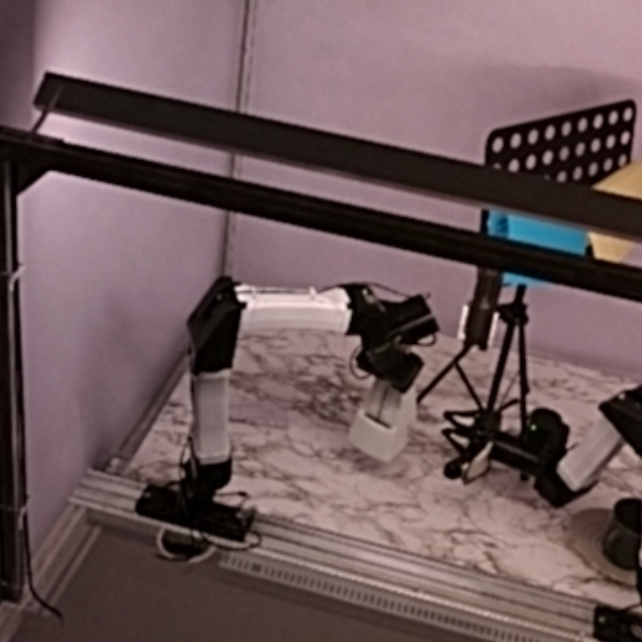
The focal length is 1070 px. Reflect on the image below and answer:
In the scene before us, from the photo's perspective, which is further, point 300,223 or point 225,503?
point 225,503

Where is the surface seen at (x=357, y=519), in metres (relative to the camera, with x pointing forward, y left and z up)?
(1.935, -0.066, -0.354)

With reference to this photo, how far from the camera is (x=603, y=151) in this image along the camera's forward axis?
192.7cm

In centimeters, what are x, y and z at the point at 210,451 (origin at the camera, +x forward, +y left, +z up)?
(177.7, 18.1, -21.4)

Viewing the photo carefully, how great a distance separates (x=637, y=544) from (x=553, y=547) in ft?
0.495

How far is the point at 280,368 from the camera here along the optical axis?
2.285 m

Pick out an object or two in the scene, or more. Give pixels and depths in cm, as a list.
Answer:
- white metronome [390, 431]: 193.1 cm
- black music stand [506, 155]: 176.3 cm

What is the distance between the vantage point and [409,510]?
6.468ft

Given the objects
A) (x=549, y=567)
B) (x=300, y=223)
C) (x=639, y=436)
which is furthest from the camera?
(x=549, y=567)

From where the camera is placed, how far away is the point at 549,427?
5.996 ft

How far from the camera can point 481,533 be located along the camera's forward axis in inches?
76.54

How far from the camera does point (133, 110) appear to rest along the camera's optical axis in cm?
129.2

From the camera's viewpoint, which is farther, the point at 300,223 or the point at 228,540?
the point at 228,540

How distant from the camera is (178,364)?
7.622ft

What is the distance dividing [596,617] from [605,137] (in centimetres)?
83.3

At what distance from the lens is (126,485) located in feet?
6.390

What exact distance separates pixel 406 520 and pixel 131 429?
57.5 cm

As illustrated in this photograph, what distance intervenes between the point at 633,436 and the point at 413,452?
556mm
